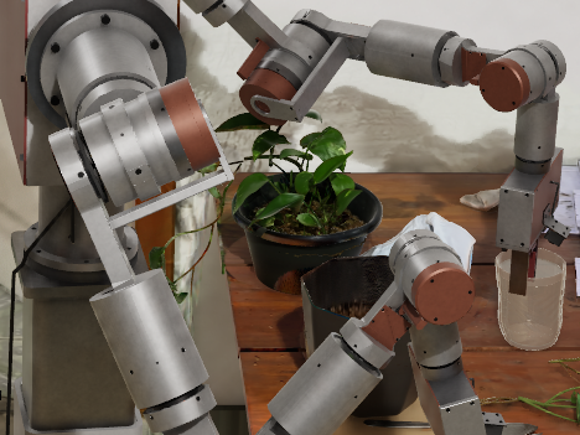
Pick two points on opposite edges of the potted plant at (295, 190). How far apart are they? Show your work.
True span ≈ 16.5 cm
Edge pixels: (235, 221), (345, 166)
Span in the image = √((345 − 235)² + (221 − 166)²) = 123 px
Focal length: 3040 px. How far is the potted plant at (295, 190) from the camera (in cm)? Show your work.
Distance from the camera = focal length × true span ÷ span in the image = 3040 × 16.5 ÷ 123 = 407.8 cm
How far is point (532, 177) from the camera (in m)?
3.822
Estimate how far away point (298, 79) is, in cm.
386.1
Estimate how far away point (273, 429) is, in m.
3.212
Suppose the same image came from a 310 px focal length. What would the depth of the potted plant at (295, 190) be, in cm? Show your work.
Distance from the camera = focal length × true span ÷ span in the image = 310 × 16.5 ÷ 123 = 41.6 cm
